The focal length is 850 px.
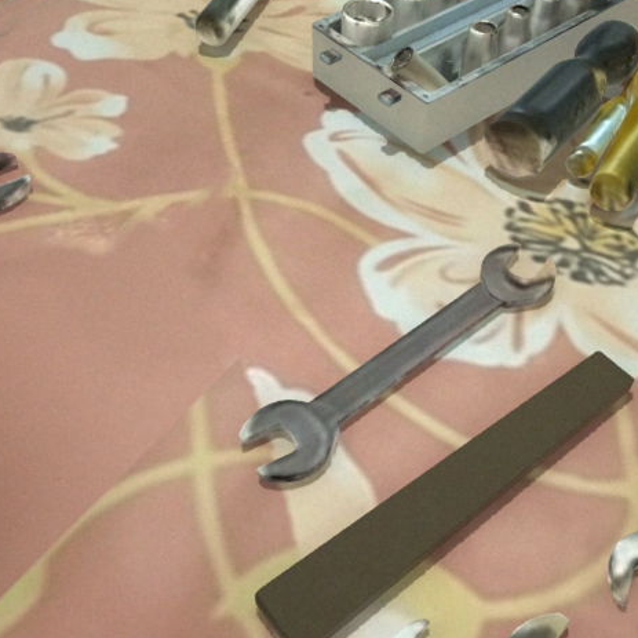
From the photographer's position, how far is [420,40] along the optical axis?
0.30 meters

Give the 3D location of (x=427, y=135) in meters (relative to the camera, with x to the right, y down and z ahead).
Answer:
(0.036, -0.061, 0.279)

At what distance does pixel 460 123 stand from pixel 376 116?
0.096 feet

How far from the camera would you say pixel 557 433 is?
0.683 ft

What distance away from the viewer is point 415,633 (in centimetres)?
18.0

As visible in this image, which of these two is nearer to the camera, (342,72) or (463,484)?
(463,484)

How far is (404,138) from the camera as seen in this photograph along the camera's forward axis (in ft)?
0.94

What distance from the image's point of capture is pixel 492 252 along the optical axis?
25.0cm

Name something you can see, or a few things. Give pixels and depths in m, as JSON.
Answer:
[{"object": "black thick screwdriver", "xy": [524, 157], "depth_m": 0.264}, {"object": "flat dark brown bar", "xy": [445, 489], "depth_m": 0.199}]

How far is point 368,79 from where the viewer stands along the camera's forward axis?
28.6cm

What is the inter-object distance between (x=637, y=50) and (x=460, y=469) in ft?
0.59

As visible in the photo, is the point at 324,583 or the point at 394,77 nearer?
the point at 324,583

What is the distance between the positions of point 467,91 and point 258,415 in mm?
135

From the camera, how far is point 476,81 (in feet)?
0.91

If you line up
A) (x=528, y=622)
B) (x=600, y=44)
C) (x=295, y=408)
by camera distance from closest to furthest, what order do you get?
(x=528, y=622) < (x=295, y=408) < (x=600, y=44)

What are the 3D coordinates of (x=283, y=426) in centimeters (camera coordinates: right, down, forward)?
(-0.9, 2.7, 21.3)

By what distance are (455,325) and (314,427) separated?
0.05 meters

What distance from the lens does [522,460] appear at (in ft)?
0.67
